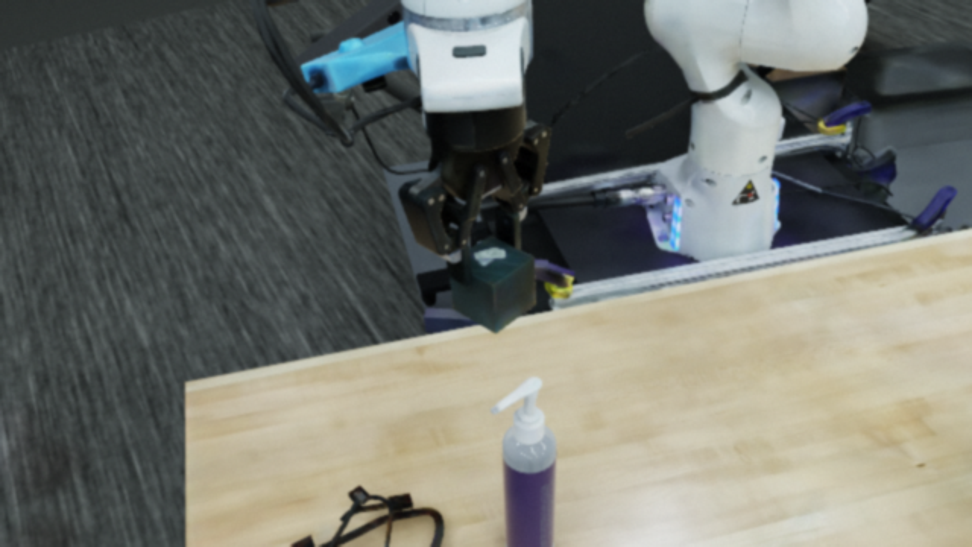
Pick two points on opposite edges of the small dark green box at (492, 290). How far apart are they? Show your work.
Actual size ~ 6.9 cm
Endpoints: (475, 321), (517, 249)
Size in the image = sqrt((517 - 475)**2 + (321 - 249)**2) = 83 px
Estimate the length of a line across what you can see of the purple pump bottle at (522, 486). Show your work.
Actual size ~ 4.6 cm
Endpoints: (503, 486), (555, 486)
Size in the image = 555 - 503 = 52 px
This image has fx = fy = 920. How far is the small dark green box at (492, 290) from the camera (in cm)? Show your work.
Distance from the camera = focal length * actual size / size in the image = 920 * 6.9 / 83 = 76.5 cm
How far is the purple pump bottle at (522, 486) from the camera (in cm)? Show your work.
Distance from the camera = focal length * actual size / size in the image = 920 * 4.6 / 52 = 81.4 cm
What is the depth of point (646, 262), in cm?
126.1
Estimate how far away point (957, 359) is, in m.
1.052
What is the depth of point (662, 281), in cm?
120.0
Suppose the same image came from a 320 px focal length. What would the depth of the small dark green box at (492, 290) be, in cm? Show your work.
Distance from the camera = focal length * actual size / size in the image = 320 * 6.9 / 83 = 26.6 cm
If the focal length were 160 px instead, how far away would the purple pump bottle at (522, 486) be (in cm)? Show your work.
Distance from the camera = focal length * actual size / size in the image = 160 * 4.6 / 52 = 14.2 cm
